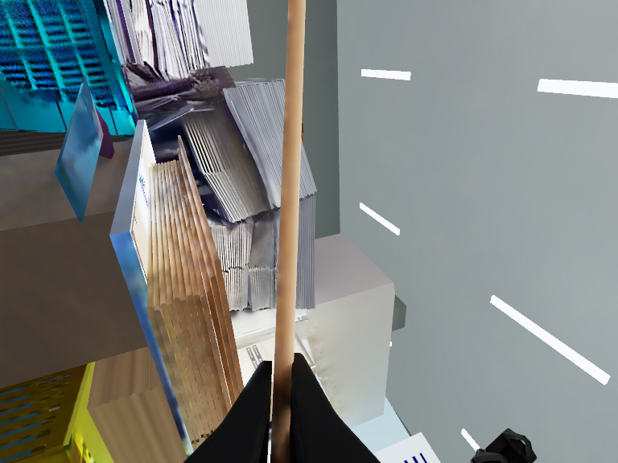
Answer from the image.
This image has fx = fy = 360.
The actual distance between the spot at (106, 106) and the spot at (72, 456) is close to 82.2 cm.
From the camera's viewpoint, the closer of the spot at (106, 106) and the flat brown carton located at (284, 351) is the flat brown carton located at (284, 351).
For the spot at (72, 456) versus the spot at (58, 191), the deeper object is the spot at (58, 191).
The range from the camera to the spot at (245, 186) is 118.3 cm.
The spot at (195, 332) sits 34.5 cm from the camera.
